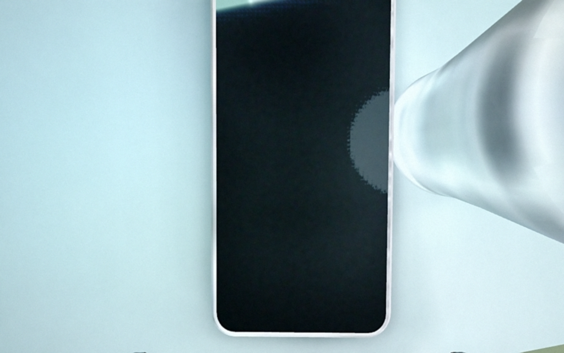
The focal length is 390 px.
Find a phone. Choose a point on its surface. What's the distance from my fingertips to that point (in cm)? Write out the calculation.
Where the fingertips would meet: pixel (296, 312), depth: about 13.9 cm
Phone: pixel (312, 80), depth: about 16.1 cm
Ahead = object depth - fingertip depth = 16.1 - 13.9 = 2.2 cm
Right of the fingertips: about 0.7 cm
Down from the fingertips: about -8.7 cm
Distance = sqrt(ahead^2 + right^2 + down^2) = sqrt(2.2^2 + 0.7^2 + (-8.7)^2) = 9.0 cm
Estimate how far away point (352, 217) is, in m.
0.163
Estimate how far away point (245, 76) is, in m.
0.161
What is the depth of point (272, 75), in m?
0.161
